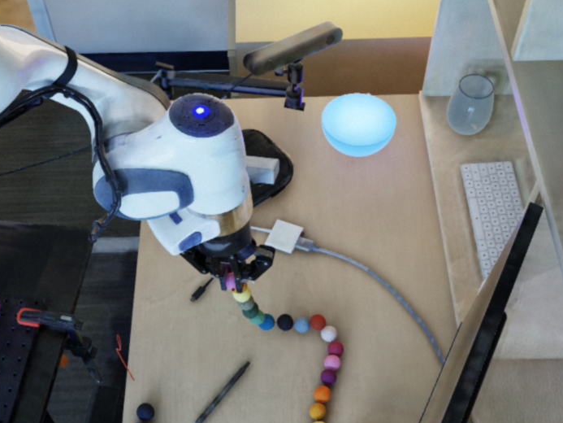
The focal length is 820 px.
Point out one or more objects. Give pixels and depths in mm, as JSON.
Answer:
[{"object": "grey cable", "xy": [307, 244], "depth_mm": 1475}, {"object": "glass container", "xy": [475, 101], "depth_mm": 1526}, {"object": "computer monitor", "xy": [462, 394], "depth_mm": 803}, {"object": "glowing lamp", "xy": [368, 123], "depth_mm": 1558}, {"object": "white adapter", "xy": [284, 237], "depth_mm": 1487}, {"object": "pen", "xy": [221, 394], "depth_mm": 1308}]

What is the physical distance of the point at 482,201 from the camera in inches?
59.52

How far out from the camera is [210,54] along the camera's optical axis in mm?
2747

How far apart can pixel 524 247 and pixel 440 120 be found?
768 mm

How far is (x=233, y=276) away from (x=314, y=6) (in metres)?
0.965

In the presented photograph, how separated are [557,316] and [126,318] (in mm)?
1332

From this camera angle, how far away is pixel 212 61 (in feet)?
9.092

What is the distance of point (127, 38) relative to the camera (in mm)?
2686

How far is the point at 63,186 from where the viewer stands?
2522 millimetres

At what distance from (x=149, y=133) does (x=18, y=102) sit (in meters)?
0.143

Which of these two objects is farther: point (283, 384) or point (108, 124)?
point (283, 384)

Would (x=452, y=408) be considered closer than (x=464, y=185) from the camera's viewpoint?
Yes

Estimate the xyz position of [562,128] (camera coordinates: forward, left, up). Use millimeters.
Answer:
(1001, -343, 102)

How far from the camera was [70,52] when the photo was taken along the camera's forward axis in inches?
36.06

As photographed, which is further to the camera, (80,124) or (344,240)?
(80,124)

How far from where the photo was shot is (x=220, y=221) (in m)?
0.989

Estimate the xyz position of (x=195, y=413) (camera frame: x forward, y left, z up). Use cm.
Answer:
(129.9, 13.7, -32.0)

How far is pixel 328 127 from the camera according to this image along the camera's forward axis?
155.2 centimetres
